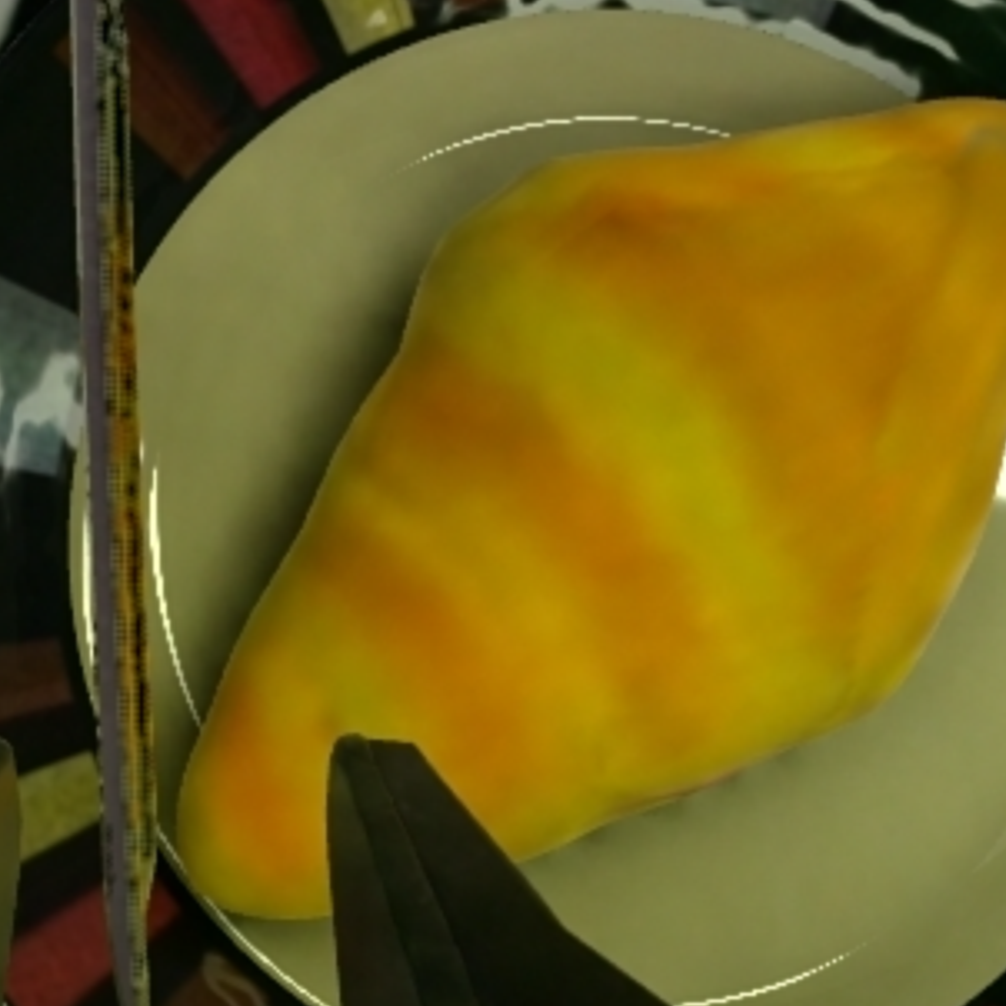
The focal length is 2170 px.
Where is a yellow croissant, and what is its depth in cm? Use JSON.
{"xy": [774, 388], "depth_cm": 26.8}
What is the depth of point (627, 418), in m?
0.269
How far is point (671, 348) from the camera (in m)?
0.269
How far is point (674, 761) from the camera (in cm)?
28.1
